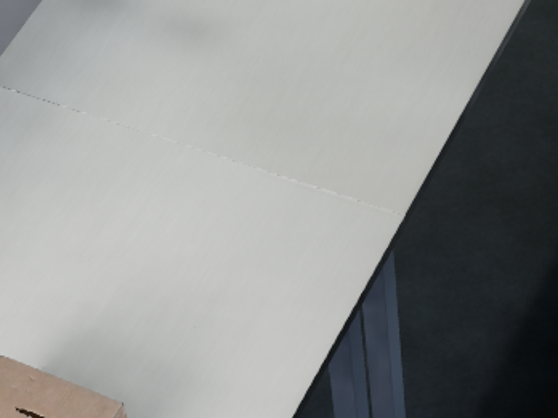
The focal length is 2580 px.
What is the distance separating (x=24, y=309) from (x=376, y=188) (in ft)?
1.708

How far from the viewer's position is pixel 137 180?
367.7cm

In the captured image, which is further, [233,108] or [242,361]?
[233,108]

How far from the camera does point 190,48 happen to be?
3.831 meters

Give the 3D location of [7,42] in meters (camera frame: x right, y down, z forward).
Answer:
(-0.458, -0.281, 4.344)

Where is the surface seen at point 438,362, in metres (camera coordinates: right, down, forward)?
(0.270, 0.260, 4.355)

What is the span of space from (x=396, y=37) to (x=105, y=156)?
471 millimetres

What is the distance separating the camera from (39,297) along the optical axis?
140.01 inches

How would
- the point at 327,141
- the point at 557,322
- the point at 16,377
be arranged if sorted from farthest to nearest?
the point at 557,322
the point at 327,141
the point at 16,377

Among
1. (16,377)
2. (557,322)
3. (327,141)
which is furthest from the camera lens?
(557,322)

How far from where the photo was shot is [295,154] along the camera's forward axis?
368.2 cm

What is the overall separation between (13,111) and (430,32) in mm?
625

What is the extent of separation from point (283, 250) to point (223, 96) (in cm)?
30.4

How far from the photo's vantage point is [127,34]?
3.860m

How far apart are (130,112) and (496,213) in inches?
39.59

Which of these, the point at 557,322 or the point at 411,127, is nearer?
the point at 411,127

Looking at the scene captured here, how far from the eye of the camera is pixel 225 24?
3.856m

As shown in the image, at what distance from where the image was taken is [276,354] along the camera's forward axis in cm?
346.1

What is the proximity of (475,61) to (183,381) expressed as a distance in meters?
0.691

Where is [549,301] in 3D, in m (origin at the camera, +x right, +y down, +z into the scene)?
(0.464, 0.160, 4.418)

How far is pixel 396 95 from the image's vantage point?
3.739m

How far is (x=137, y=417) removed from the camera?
3414 millimetres

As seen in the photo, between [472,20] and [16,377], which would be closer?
[16,377]
